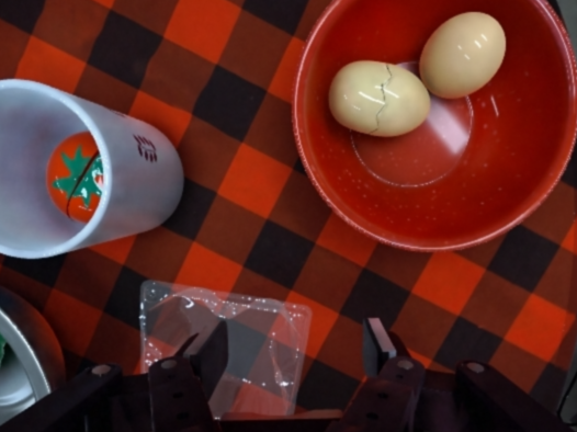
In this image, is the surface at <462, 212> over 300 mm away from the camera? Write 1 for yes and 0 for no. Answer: 0
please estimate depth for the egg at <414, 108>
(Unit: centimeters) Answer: Seen from the camera, the egg at <414, 108> lies at a depth of 21.0 cm.
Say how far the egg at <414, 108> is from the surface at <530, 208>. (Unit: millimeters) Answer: The 3D distance between the egg at <414, 108> and the surface at <530, 208> comes to 89 mm.
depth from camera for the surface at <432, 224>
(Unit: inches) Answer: The estimated depth of the surface at <432, 224> from the camera is 9.0 in.
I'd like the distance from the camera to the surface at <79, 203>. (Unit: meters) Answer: The camera sees the surface at <79, 203> at a depth of 0.217 m.
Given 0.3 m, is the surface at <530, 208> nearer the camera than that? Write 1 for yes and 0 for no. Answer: 1
